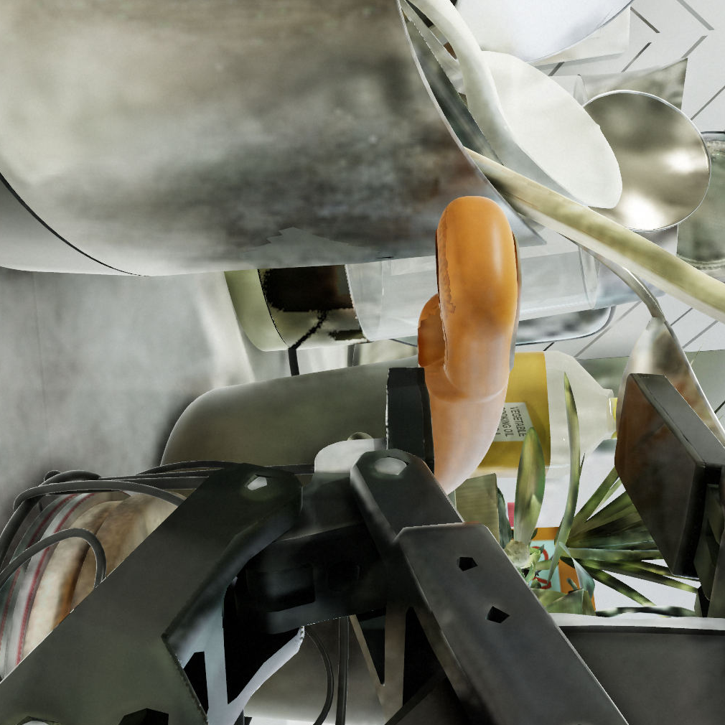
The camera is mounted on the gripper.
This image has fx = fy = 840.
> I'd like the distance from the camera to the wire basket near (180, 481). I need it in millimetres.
I'd estimate 239 mm.
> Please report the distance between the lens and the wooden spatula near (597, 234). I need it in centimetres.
18.0 cm, roughly.
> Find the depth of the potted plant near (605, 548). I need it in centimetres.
The potted plant near (605, 548) sits about 65.6 cm away.
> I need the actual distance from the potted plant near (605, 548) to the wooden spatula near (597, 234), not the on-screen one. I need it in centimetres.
About 52.6 cm, straight-line.
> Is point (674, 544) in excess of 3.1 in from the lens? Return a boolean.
True
